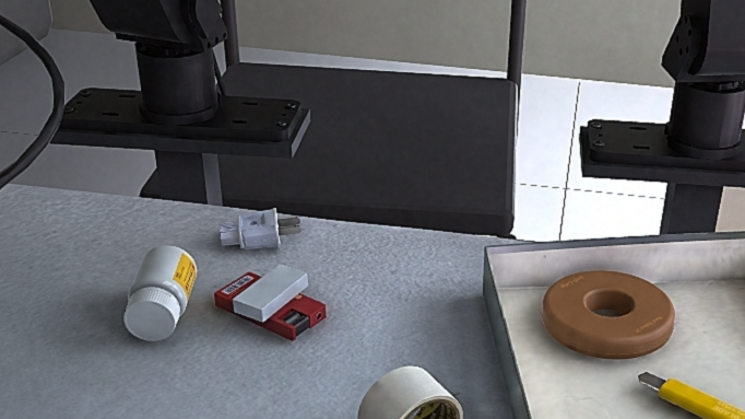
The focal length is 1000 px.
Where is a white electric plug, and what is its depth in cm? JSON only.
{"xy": [259, 236], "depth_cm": 73.2}
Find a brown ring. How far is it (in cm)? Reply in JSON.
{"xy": [652, 310], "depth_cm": 65.8}
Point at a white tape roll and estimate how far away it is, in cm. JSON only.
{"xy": [389, 400], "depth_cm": 53.3}
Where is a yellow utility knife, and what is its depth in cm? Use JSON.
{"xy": [683, 391], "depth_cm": 59.3}
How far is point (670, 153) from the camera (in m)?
0.854
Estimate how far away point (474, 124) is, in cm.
124.3
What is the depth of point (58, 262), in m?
0.713
